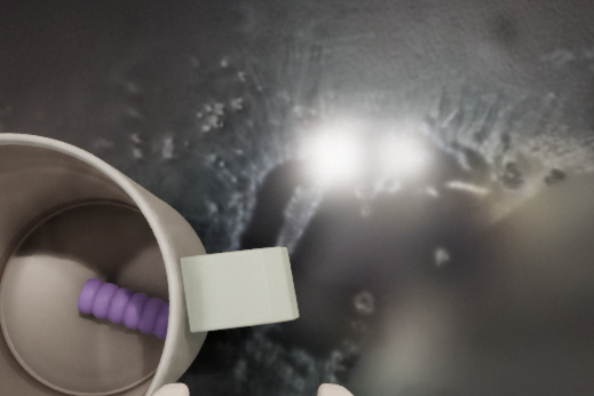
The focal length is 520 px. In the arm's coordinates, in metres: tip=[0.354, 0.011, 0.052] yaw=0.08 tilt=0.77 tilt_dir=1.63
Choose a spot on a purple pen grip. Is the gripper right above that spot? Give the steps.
Purple pen grip: at (125, 299)
Where the gripper would land: (243, 339)
Offset right in the picture ≈ -0.045 m
Offset up in the picture ≈ 0.017 m
Picture right, in the arm's axes = (cos(yaw), sin(yaw)) = (cos(0.08), sin(0.08)) = (0.997, 0.080)
Picture up, in the arm's axes = (-sin(yaw), cos(yaw)) = (-0.080, 0.997)
Move = offset right × picture right + offset up × picture up = -0.045 × (0.997, 0.080) + 0.017 × (-0.080, 0.997) = (-0.046, 0.013) m
Target = tip + move = (0.354, 0.011) + (-0.046, 0.013) = (0.308, 0.024) m
Distance to move = √((-0.046)² + 0.013²) = 0.048 m
Lined up (within 0.02 m)? 0.048 ≥ 0.02, so no
